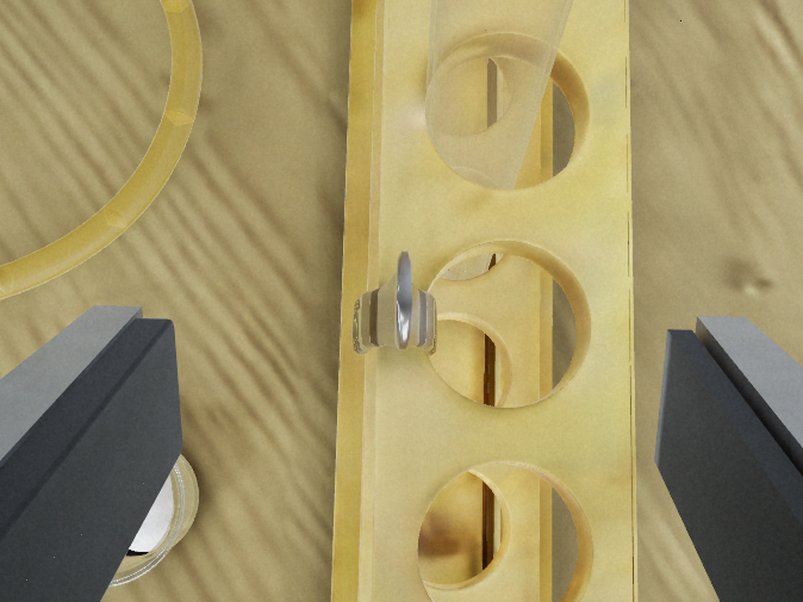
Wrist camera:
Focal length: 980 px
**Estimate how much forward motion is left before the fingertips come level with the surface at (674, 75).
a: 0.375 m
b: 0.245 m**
b

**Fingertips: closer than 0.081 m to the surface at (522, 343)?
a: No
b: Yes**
a

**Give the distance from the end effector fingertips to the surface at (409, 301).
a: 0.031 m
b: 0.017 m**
b

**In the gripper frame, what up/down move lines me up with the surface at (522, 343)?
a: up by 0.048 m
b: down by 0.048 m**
b

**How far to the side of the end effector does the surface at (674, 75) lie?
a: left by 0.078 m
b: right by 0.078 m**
b

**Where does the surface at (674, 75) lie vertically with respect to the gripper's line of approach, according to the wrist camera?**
up by 0.006 m

